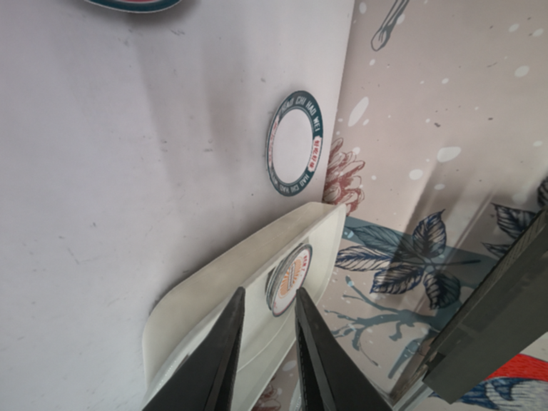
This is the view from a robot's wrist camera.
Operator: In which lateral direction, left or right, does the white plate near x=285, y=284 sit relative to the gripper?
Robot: right
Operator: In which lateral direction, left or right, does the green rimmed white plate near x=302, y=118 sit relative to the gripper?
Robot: right
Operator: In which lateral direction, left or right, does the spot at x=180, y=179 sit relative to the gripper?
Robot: left
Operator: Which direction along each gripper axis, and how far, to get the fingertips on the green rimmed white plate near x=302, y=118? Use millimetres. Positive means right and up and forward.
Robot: (54, 100, 278)
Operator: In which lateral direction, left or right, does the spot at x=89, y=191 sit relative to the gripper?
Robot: left
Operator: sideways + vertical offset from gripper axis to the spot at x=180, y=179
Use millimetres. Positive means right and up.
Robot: (-98, 35)
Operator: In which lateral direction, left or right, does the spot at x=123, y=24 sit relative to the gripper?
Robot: left
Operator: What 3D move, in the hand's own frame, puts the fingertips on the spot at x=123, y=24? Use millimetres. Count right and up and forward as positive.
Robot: (-105, 151, 98)
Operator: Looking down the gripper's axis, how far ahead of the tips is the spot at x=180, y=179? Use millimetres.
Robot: 110
